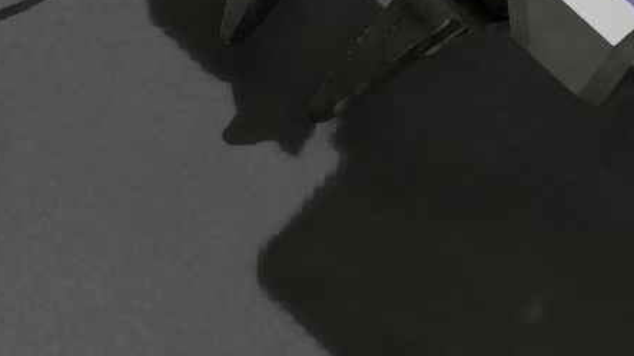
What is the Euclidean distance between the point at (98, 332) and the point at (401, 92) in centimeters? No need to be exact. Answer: 12 cm
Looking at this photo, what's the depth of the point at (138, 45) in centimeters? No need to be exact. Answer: 121 cm
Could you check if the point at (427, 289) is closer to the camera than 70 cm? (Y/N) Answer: N
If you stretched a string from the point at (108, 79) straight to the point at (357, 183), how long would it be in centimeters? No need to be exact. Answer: 8 cm
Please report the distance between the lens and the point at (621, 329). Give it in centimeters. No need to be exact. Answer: 117 cm
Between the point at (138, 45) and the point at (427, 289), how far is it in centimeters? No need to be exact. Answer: 12 cm
